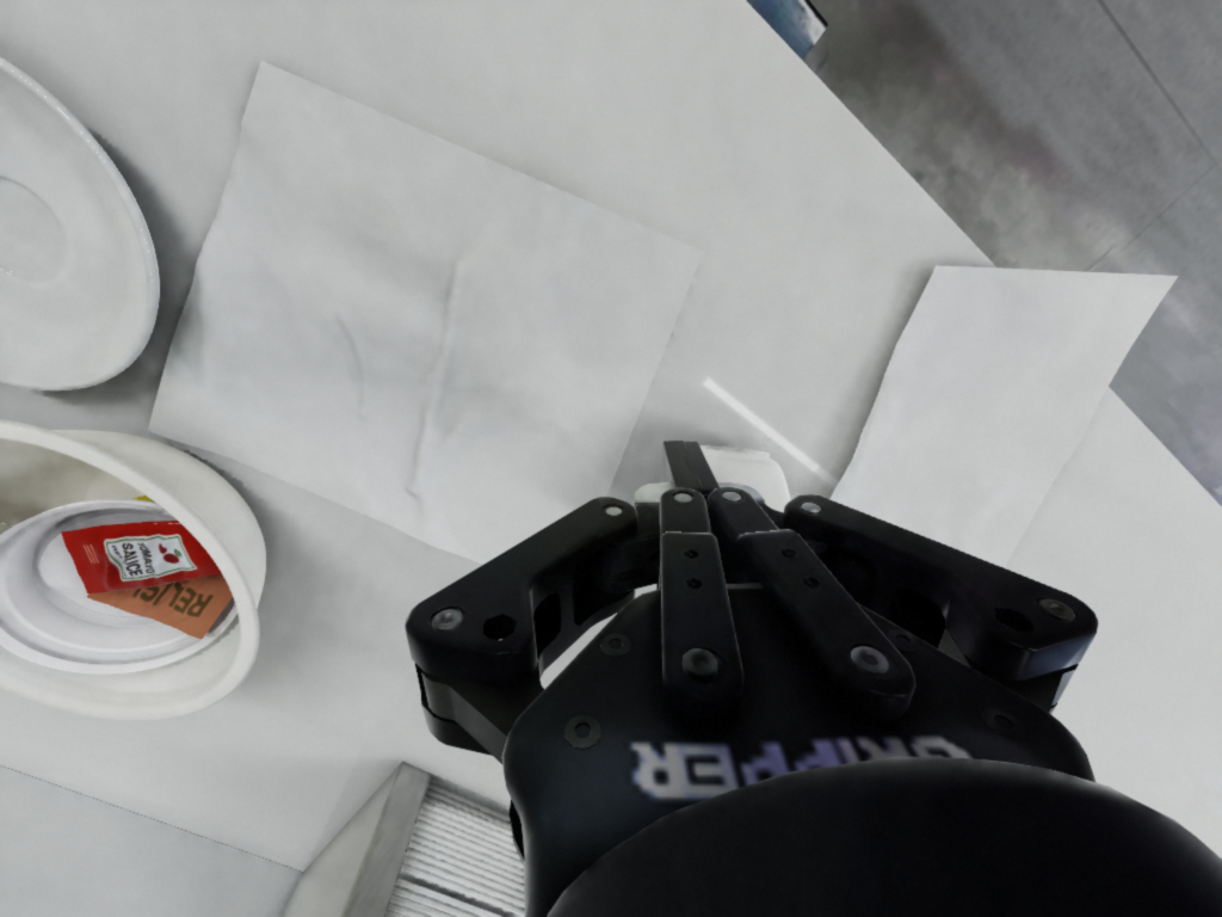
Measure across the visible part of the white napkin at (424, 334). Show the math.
Actual size ≈ 18.9 cm
Endpoints: (203, 245), (636, 420)
Size in pixels = √((636 − 203)² + (420 − 245)²) = 467 px
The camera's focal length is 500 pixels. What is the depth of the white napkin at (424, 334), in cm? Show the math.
Distance from the camera = focal length × actual size ÷ size in pixels = 500 × 18.9 ÷ 467 = 20.2 cm
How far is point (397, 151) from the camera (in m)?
0.186
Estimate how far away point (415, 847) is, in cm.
30.4
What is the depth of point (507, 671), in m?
0.082
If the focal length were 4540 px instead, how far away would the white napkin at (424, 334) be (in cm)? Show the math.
Distance from the camera = focal length × actual size ÷ size in pixels = 4540 × 18.9 ÷ 467 = 183.7 cm
